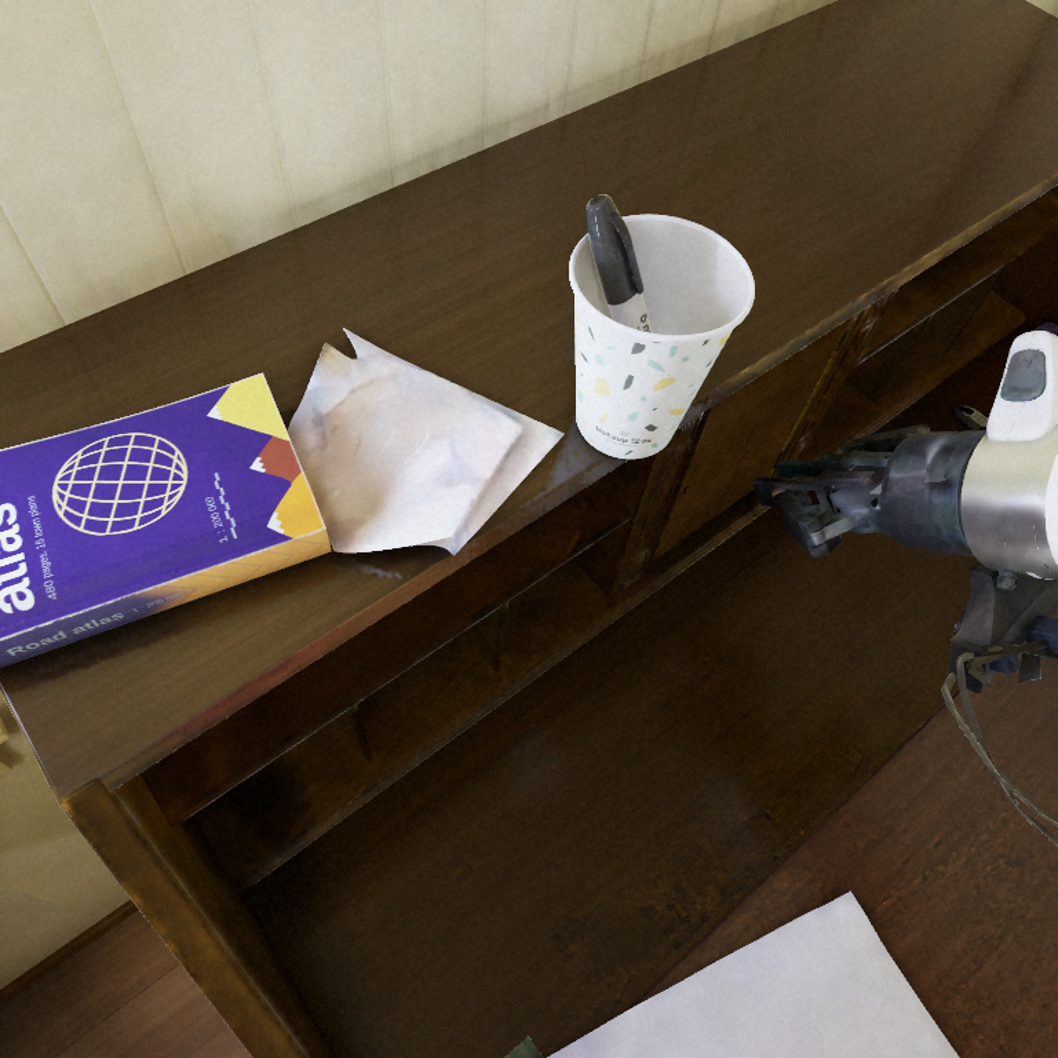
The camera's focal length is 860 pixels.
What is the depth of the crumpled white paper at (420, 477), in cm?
48.8
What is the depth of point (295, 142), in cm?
55.7
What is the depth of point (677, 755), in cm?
66.5
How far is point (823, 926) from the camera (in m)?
0.605
